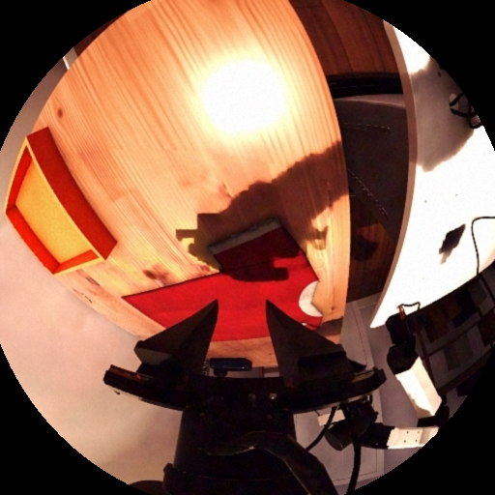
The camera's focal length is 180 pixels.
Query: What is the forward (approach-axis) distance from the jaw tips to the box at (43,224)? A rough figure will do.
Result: I'd say 0.07 meters.
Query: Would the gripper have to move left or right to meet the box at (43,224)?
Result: Should be left.
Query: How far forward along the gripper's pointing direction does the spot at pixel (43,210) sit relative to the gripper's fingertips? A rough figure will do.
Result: Estimated 0.06 meters.
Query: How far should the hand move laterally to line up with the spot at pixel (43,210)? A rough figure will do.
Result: 0.36 meters to the left or so.
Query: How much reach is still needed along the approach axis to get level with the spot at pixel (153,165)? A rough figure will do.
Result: Still 0.05 meters.
